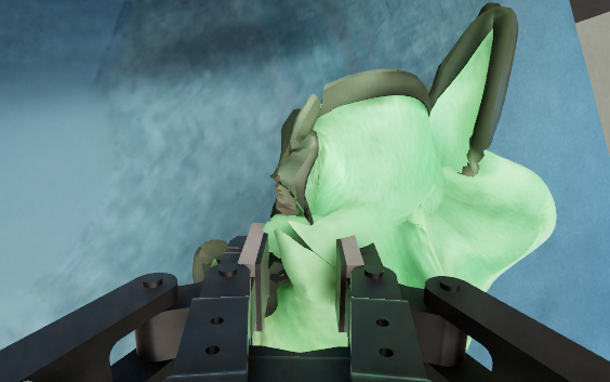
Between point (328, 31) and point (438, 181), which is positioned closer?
point (438, 181)

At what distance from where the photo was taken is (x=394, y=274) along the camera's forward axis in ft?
0.370

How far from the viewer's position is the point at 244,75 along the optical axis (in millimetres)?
237

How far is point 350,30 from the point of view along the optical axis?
26.1 cm

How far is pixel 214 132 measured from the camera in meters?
0.232

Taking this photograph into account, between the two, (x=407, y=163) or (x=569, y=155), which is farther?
(x=569, y=155)

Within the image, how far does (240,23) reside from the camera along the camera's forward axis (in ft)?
0.771

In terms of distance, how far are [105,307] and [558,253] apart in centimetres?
34.4

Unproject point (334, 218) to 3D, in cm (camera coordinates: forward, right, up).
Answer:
(14.3, 1.0, -0.9)

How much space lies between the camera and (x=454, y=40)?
11.46 inches

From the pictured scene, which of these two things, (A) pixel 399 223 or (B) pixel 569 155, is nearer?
(A) pixel 399 223

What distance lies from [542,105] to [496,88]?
6.77 inches

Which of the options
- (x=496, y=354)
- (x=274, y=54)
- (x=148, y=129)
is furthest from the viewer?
(x=274, y=54)

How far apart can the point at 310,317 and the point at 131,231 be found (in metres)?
0.118

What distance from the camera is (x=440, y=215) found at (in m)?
0.207

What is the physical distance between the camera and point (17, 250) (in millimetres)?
198

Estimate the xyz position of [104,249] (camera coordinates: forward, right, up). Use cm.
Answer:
(21.2, -10.1, -3.0)

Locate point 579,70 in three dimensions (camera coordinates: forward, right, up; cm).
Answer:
(33.8, 21.4, 9.4)

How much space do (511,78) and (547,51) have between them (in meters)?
0.043

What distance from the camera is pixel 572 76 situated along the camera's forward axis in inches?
13.20

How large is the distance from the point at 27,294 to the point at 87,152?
74mm

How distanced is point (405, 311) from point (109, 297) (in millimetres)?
68

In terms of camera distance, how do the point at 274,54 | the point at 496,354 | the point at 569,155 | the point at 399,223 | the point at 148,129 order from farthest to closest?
the point at 569,155 → the point at 274,54 → the point at 148,129 → the point at 399,223 → the point at 496,354
